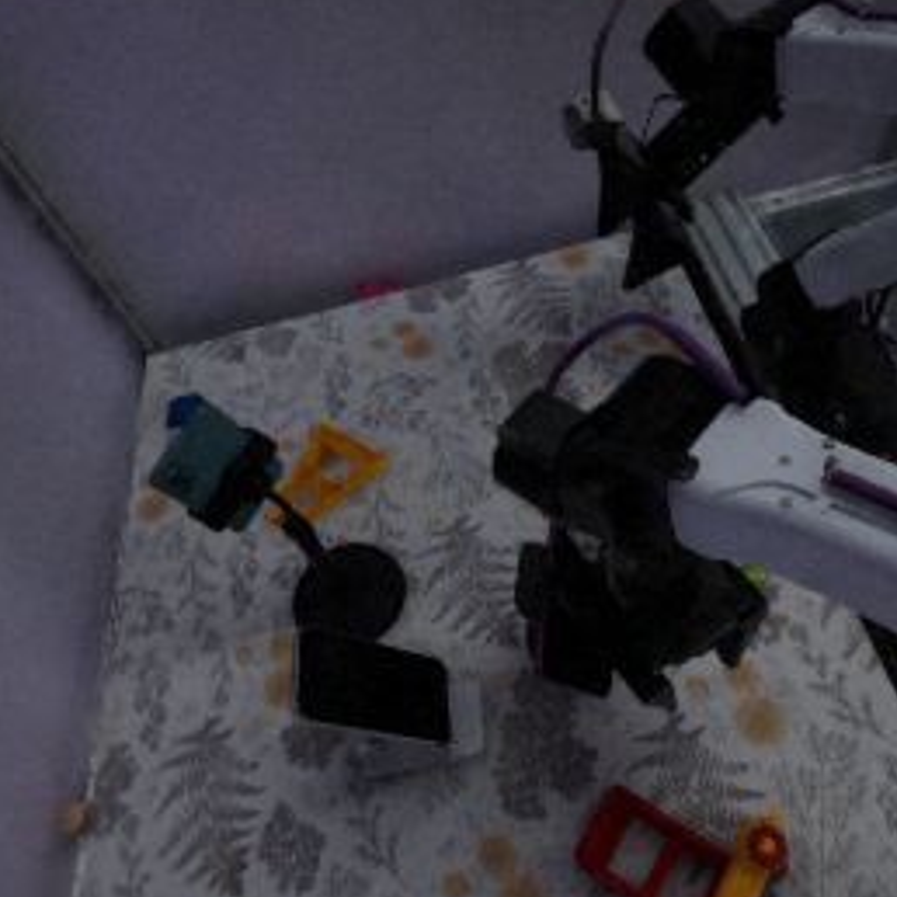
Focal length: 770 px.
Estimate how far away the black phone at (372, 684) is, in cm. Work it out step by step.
Real size ≈ 7.0 cm
Opposite edges: (364, 733), (379, 643)
Size in pixels = √((379 − 364)² + (733 − 643)²) = 91 px
Distance from the camera = focal length × real size / size in pixels = 770 × 7.0 / 91 = 59.2 cm
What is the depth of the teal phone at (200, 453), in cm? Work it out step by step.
Real size ≈ 6.8 cm
Opposite edges: (173, 496), (225, 416)
Size in pixels = √((225 − 173)² + (496 − 416)²) = 95 px
Distance from the camera = focal length × real size / size in pixels = 770 × 6.8 / 95 = 55.1 cm
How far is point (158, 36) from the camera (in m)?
0.749
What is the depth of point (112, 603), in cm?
82.1
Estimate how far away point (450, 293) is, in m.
0.997
